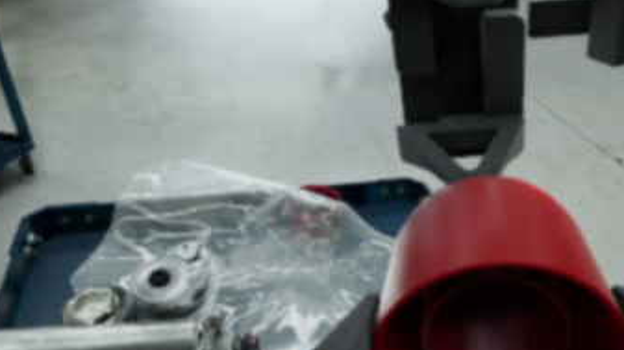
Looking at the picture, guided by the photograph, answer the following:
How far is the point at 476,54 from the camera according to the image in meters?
0.265

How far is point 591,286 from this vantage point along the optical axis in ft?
0.283

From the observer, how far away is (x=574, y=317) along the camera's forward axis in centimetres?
12.4

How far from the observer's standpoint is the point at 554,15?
260 mm

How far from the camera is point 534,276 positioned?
0.102 metres

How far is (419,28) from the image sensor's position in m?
0.244

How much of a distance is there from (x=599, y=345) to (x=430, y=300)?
0.043 metres

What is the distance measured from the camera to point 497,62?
244 mm

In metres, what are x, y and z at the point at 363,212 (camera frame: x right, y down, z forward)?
(0.068, 0.044, 0.612)

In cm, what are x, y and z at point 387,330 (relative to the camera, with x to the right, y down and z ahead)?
(1.9, 3.8, 12.3)

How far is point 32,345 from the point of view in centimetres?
24.5

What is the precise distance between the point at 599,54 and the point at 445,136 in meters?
0.098

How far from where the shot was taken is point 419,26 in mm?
244

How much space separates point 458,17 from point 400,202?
39.1 cm

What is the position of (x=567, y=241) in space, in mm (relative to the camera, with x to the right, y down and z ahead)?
(55, 14, 99)

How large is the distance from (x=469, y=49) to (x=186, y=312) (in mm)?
191
